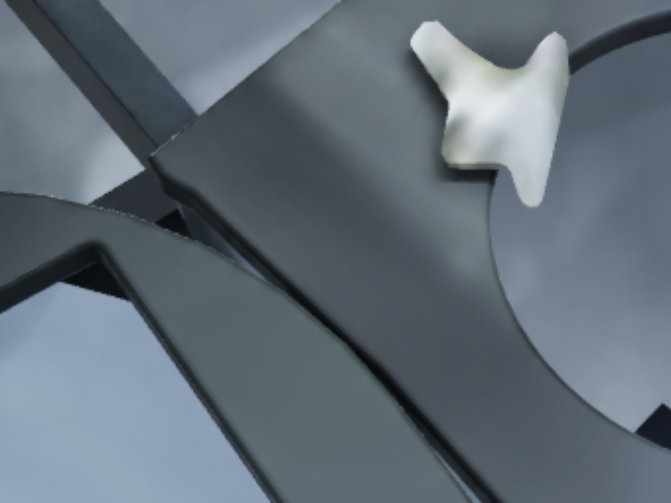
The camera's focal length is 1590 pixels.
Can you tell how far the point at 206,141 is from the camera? 22.9 inches
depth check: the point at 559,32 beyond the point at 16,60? no
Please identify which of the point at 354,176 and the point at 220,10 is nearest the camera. the point at 354,176
